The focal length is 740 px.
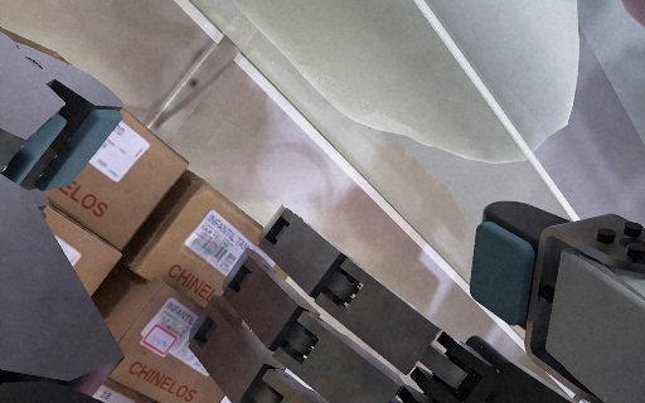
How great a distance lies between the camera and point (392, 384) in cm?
33.7

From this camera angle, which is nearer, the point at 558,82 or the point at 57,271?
the point at 57,271

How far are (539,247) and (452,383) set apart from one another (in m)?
0.18

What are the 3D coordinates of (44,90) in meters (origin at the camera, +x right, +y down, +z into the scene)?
(-0.052, -0.021, 0.138)

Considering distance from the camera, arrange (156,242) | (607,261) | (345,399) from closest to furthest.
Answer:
(607,261)
(345,399)
(156,242)

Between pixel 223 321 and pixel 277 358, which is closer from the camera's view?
pixel 277 358

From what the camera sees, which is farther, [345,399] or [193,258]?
[193,258]

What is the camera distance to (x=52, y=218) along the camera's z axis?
0.38 m

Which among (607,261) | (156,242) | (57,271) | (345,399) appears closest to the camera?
(57,271)

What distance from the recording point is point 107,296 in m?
0.43

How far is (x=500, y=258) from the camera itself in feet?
0.58

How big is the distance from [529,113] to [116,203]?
24.3 centimetres

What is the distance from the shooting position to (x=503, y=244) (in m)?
0.17

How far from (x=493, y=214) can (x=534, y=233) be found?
1.3 centimetres

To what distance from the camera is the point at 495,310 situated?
181 millimetres

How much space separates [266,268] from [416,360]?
4.13 inches

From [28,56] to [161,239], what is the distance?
0.895ft

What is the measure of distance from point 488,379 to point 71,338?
29.3cm

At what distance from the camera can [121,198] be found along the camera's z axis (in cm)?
39.7

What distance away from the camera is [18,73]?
0.14 m

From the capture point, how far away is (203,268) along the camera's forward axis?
43.8 cm

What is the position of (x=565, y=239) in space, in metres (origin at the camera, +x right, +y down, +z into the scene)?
(0.053, 0.008, 0.161)

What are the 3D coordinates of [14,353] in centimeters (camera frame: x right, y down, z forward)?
(-2.6, 1.3, 6.3)
